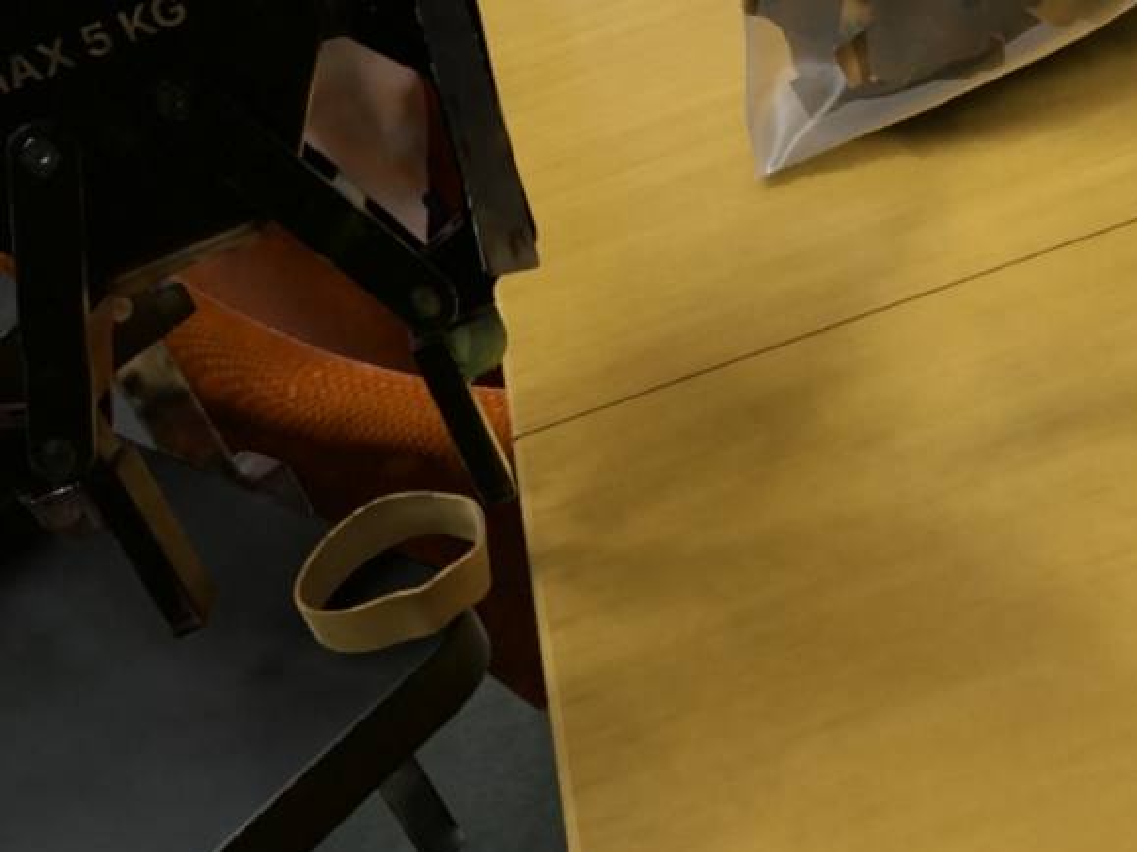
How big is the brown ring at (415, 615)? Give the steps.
Actual size ≈ 4.3 cm
Opposite edges: (294, 596), (486, 543)
Size in the image = √((486 − 294)² + (596 − 543)²) = 199 px
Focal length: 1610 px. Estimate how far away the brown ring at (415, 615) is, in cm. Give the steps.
Distance = focal length × actual size ÷ size in the image = 1610 × 4.3 ÷ 199 = 34.8 cm
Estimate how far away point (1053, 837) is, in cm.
25.7
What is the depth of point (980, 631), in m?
0.297
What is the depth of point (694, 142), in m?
0.491
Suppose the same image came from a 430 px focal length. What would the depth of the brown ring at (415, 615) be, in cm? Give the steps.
Distance = focal length × actual size ÷ size in the image = 430 × 4.3 ÷ 199 = 9.3 cm
